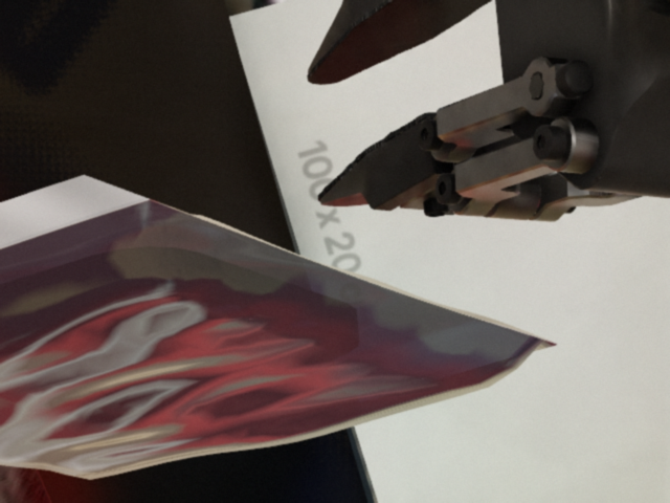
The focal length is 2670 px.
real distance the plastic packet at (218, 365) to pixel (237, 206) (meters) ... 0.198
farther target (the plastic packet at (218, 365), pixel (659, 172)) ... plastic packet at (218, 365)
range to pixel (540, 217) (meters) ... 0.530
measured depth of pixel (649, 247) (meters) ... 1.030
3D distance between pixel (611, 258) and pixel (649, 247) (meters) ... 0.016
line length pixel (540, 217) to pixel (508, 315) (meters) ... 0.499
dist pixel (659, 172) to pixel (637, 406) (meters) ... 0.589
